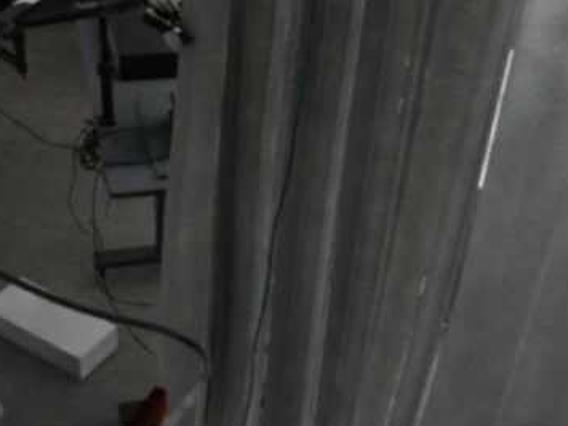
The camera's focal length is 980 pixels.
Please tell me the depth of the spot at (463, 132) as seen from the camera.
=> 8.0 ft.
Please tell me the depth of the spot at (484, 79) as seen from the camera.
=> 7.8 ft.
Please tell me the depth of the spot at (360, 66) as seen from the camera.
=> 7.7 ft.
Please tell me the depth of the spot at (124, 351) as seen from the camera.
=> 12.0 ft.
Please tell me the depth of the spot at (229, 205) as seen from the camera.
=> 8.2 ft.
Please tell me the depth of the spot at (231, 330) as seen from the camera.
=> 8.7 ft.
How far back from the lens is the spot at (472, 111)?
=> 7.9 ft.
What's the length of the vector from the spot at (472, 111) to the spot at (231, 330)?
=> 2.8 ft.
